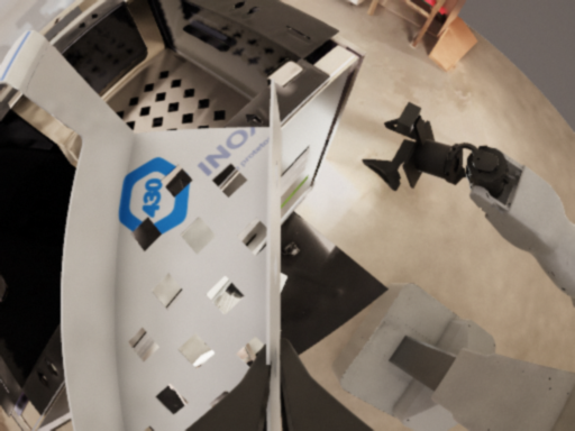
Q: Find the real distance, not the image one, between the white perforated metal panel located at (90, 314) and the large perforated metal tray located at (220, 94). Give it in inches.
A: 12.0 in.
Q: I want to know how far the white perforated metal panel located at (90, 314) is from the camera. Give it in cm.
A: 10.3 cm.
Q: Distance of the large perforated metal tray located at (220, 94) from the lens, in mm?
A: 334 mm.
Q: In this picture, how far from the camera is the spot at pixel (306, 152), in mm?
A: 335 mm.
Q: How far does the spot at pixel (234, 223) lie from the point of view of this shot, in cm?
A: 13.7 cm.
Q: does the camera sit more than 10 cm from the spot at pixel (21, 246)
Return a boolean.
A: True
